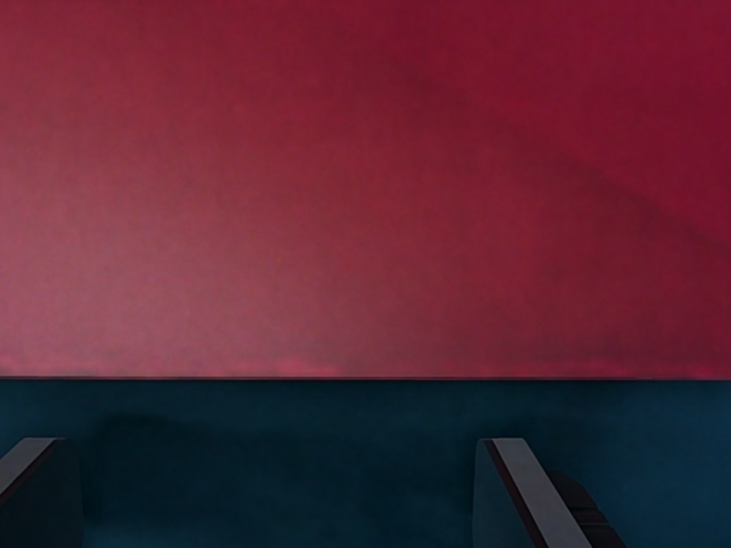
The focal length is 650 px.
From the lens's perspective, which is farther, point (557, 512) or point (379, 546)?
point (379, 546)

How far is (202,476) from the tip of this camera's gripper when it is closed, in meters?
0.02

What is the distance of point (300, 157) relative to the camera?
10.0cm

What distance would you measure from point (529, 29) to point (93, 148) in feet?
0.23

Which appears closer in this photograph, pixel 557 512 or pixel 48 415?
pixel 557 512

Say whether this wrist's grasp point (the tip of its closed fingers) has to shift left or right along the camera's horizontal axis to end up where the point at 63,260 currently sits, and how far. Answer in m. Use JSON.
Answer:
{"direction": "left", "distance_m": 0.032}

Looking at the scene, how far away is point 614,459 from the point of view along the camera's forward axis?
118mm

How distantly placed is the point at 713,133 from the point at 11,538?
0.12 metres

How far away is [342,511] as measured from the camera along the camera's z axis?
0.12 meters

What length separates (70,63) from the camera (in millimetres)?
98

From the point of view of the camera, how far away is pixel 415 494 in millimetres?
117

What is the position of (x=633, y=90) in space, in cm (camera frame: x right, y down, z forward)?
(4.1, -2.8, 10.1)

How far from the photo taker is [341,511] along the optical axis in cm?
11.6

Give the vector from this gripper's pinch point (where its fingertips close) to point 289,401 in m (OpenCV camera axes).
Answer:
(0.001, -0.013, 0.008)

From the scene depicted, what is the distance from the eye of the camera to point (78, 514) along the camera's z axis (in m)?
0.11

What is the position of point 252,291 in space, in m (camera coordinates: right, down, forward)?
(-0.018, 0.003, 0.101)

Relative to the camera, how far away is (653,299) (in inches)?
4.06

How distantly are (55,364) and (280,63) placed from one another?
5.9 centimetres

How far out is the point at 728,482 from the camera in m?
0.12

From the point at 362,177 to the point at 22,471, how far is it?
0.07 metres

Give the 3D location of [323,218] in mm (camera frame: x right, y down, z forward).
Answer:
(-7, -9, 100)

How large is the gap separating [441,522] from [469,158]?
6.5 centimetres

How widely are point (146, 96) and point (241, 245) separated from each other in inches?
1.07
